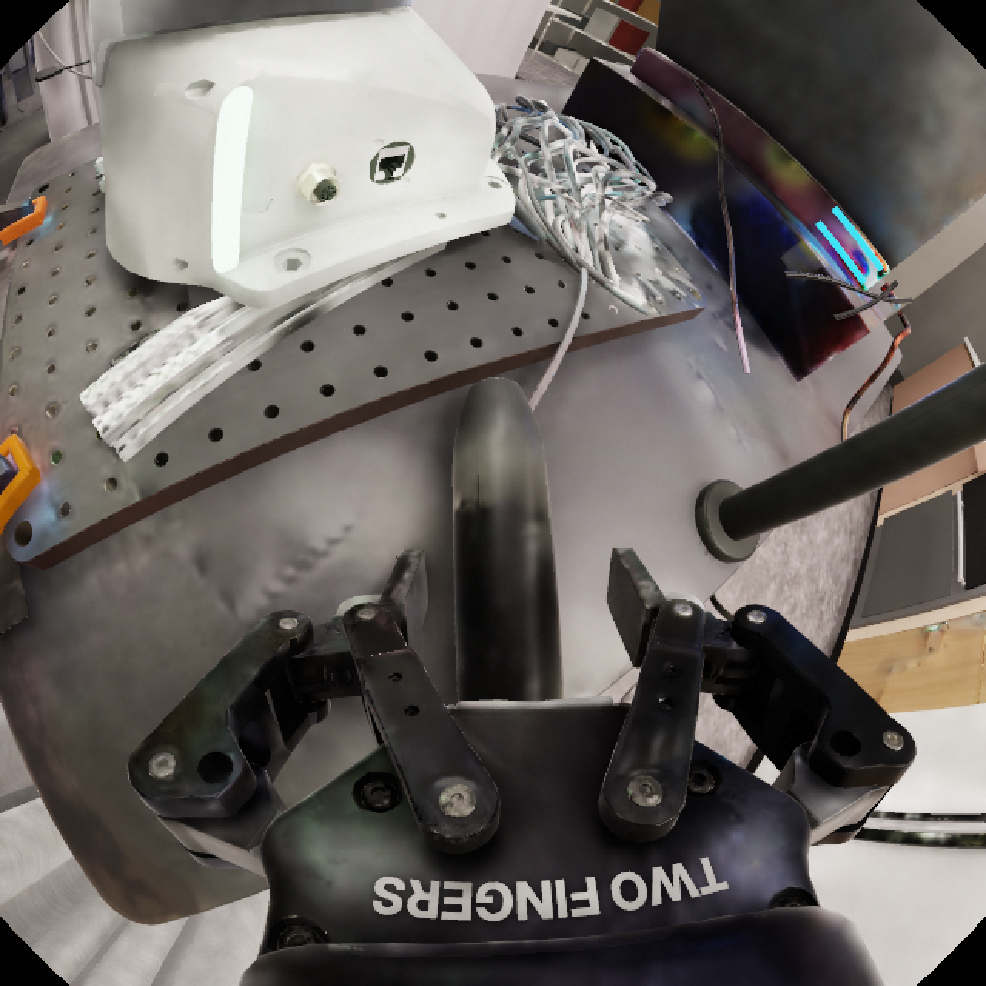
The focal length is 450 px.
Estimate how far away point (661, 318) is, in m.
0.271
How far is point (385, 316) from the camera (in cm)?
19.8
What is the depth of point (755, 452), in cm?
28.0
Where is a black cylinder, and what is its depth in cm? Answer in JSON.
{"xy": [510, 640], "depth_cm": 14.3}
